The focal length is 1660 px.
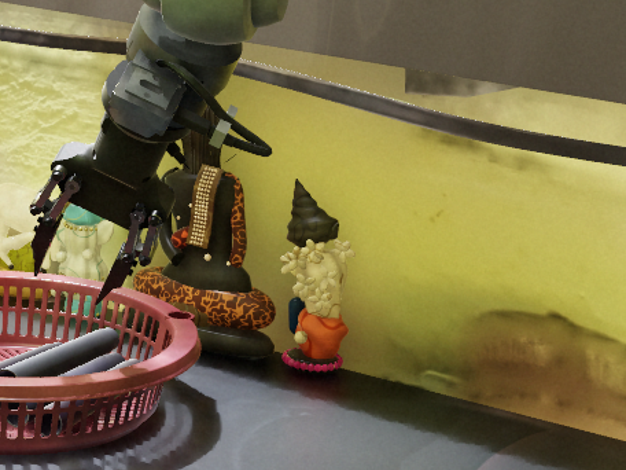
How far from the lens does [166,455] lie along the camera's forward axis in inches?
50.78

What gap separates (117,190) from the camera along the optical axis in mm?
1205

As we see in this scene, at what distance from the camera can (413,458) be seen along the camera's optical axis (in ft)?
4.373

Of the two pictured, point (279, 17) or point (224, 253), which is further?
point (224, 253)

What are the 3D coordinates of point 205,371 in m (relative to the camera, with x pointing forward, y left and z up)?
(1.492, 0.097, -0.123)

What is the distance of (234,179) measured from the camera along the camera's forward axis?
1536 millimetres

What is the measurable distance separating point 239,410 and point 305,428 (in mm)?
63

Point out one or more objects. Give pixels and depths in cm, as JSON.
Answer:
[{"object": "dark gray tube", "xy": [91, 349], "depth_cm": 139.8}]

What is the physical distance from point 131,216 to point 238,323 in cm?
35.3

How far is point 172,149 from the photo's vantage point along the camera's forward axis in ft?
3.882

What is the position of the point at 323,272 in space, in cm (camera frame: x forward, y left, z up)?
(149.8, -0.9, -3.4)

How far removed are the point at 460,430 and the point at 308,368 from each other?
0.557 feet

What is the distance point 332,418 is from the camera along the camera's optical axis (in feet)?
4.610

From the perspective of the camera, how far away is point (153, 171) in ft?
3.909

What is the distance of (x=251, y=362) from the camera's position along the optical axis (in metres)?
1.531

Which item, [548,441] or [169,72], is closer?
[169,72]

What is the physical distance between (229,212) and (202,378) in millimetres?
164

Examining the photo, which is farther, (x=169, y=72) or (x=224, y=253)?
(x=224, y=253)
